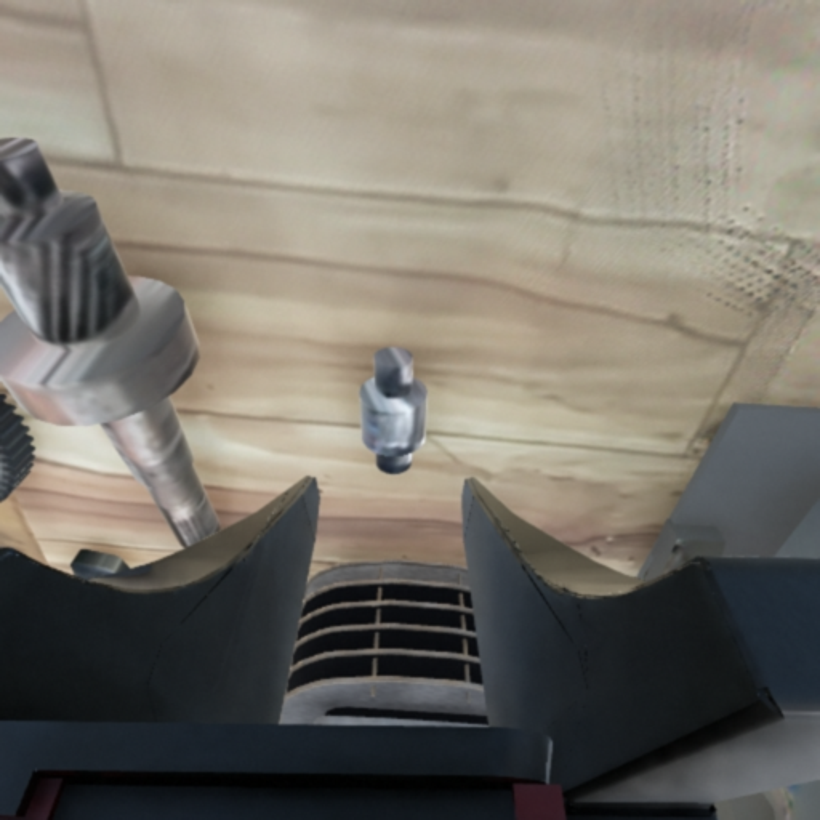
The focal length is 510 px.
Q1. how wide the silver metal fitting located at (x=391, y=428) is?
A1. 0.8 inches

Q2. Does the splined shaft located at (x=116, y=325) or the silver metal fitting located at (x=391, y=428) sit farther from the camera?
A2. It's the silver metal fitting.

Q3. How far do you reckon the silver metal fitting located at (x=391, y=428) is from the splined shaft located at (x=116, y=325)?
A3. My estimate is 3.1 inches.

